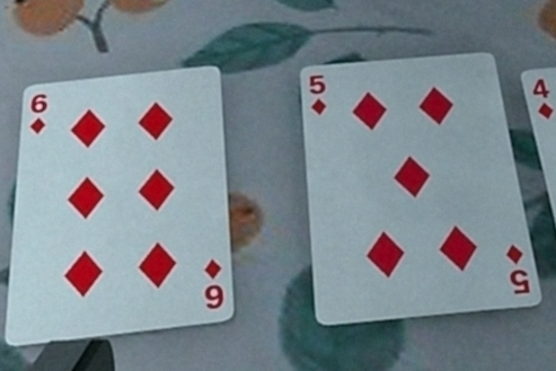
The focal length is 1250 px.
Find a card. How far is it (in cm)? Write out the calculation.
Location: (118, 259)
Edges: (14, 212), (227, 199)
Size in the image = sqrt((227 - 14)^2 + (212 - 199)^2) = 213 px
Actual size: about 5.7 cm
Depth = focal length * actual size / size in the image = 1250 * 5.7 / 213 = 33.5 cm
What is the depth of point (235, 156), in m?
0.350
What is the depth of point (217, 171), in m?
0.343
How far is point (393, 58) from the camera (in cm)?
37.2
